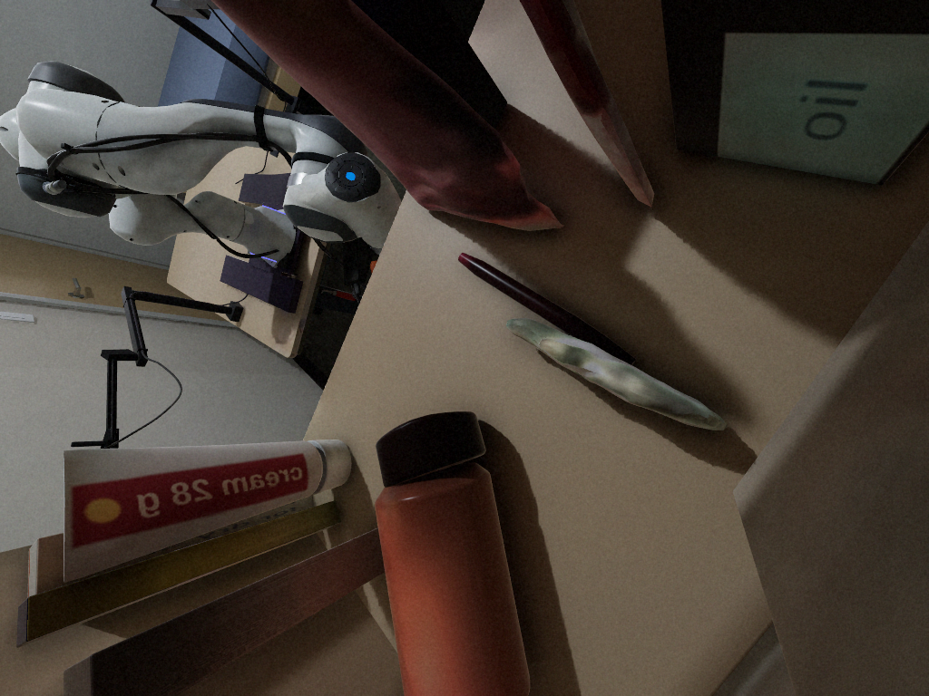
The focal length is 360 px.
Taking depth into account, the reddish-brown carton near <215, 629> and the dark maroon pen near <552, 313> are 17 cm apart.
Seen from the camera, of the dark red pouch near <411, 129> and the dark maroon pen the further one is the dark maroon pen.
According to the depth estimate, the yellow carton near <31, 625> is 12 cm from the camera.
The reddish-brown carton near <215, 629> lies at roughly 12 cm from the camera.
